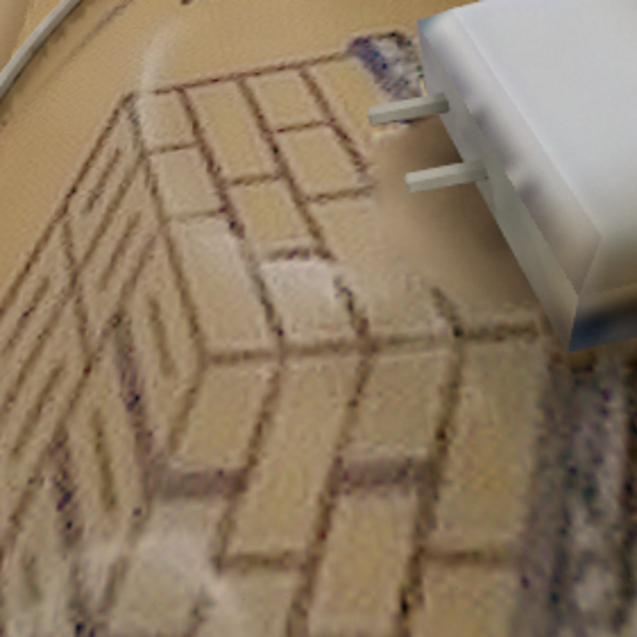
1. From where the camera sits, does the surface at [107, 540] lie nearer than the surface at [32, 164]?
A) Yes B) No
A)
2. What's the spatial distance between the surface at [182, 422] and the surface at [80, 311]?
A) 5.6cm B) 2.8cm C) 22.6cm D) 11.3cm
B)
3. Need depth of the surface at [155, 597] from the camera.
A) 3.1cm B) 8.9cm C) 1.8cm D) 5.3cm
B)
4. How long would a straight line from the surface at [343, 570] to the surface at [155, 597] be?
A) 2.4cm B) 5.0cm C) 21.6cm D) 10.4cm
A)
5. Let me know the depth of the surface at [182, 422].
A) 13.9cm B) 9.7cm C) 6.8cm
B)
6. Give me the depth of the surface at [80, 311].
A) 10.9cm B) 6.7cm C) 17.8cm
A)
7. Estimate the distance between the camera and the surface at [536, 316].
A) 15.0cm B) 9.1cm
B)
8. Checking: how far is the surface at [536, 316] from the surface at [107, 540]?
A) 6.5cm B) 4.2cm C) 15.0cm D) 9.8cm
A)
